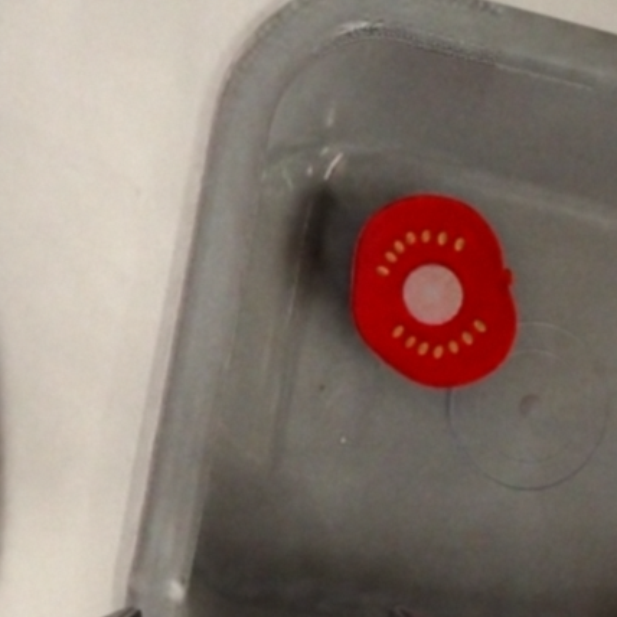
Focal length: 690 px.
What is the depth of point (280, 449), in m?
0.221
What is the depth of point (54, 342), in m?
0.149
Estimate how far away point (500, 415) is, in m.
0.232
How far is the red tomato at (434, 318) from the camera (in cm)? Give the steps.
True size ≈ 5.7 cm
Opposite edges: (422, 194), (441, 387)
Size in pixels = √((441 − 422)² + (387 − 194)²) = 194 px
Depth = focal length × true size ÷ size in pixels = 690 × 5.7 ÷ 194 = 20.3 cm
